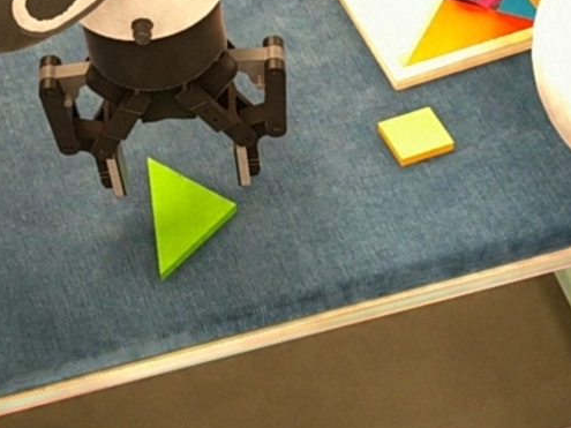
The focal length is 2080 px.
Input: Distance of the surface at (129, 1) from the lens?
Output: approximately 41.0 inches
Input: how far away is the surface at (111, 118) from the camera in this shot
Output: approximately 46.0 inches
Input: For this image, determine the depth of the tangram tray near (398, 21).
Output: approximately 53.0 inches
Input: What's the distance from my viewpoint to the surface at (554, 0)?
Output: approximately 32.3 inches
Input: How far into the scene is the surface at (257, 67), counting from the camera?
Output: approximately 45.0 inches
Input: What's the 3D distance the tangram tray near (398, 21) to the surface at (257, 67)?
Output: approximately 8.9 inches
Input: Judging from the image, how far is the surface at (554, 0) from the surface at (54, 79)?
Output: approximately 15.7 inches
